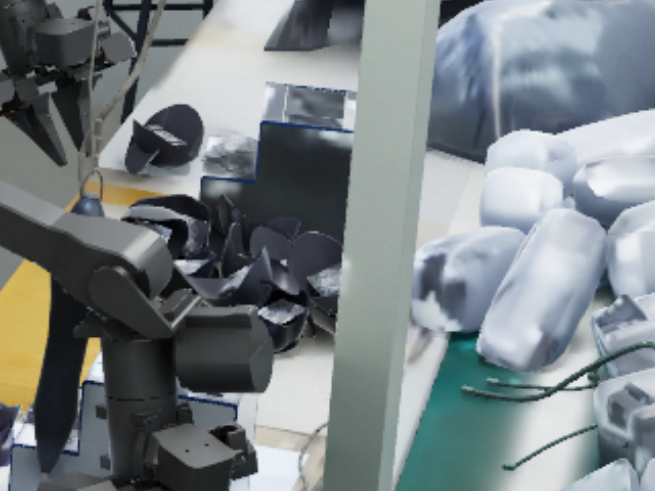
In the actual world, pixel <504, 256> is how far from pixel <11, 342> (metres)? Roughly 0.52 meters
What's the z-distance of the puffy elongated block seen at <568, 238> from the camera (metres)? Roughly 2.83 meters
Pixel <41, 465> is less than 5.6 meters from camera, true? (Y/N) Y
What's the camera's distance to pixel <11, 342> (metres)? Roughly 2.70 meters
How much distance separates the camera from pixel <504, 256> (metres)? Roughly 2.87 meters
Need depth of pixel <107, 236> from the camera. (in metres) Roughly 2.13 meters
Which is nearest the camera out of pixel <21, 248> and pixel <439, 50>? Pixel <21, 248>
